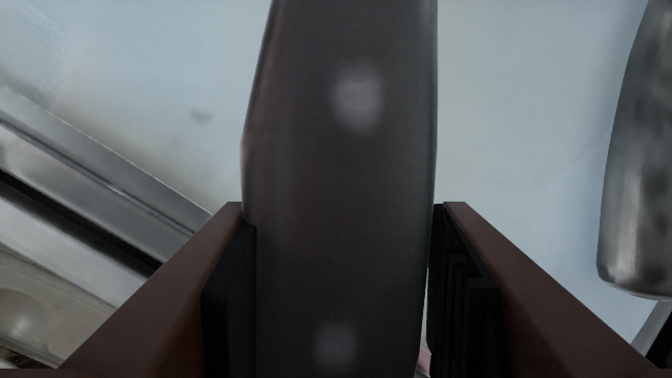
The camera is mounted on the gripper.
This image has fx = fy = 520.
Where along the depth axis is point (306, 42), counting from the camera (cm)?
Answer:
Roughly 8.5 centimetres
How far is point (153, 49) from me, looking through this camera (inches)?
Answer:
Roughly 6.5 inches
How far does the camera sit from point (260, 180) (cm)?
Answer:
Roughly 8.4 centimetres
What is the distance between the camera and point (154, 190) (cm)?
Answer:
Roughly 19.2 centimetres
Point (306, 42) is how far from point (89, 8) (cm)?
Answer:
Roughly 11.1 centimetres
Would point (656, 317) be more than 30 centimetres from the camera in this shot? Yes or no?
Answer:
No
